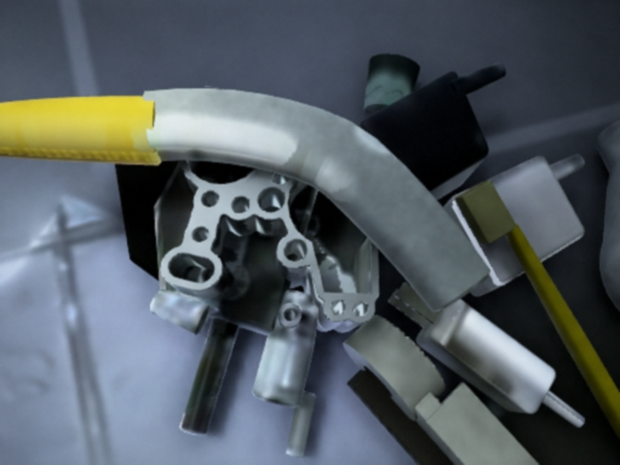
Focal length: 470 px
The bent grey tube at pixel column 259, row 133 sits 13.7 centimetres from the camera.
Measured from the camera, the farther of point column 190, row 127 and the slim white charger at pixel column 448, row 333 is the slim white charger at pixel column 448, row 333.
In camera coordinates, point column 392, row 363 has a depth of 13.8 centimetres.
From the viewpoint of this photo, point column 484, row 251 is 16.2 centimetres away.
